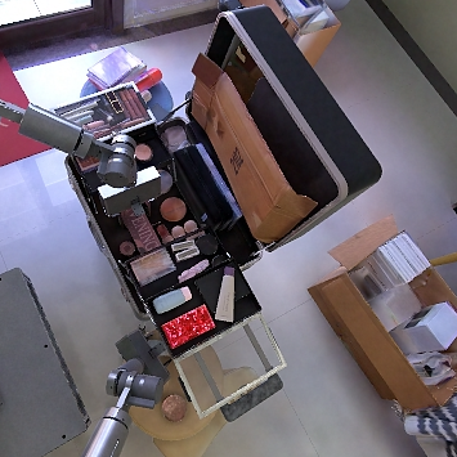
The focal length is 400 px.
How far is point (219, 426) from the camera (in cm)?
124.1
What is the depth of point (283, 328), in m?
1.728
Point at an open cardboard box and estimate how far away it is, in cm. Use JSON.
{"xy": [399, 373], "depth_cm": 147.1}
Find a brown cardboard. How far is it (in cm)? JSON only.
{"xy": [285, 209], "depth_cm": 93.5}
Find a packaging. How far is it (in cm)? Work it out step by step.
Location: (382, 268)
Endpoints: (377, 251), (401, 285)
Size in pixels = sqrt((401 - 377)^2 + (285 - 251)^2) = 42 px
True size ≈ 15.4 cm
Depth = focal length * true size / size in pixels = 400 * 15.4 / 42 = 146.7 cm
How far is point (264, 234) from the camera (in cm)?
107.5
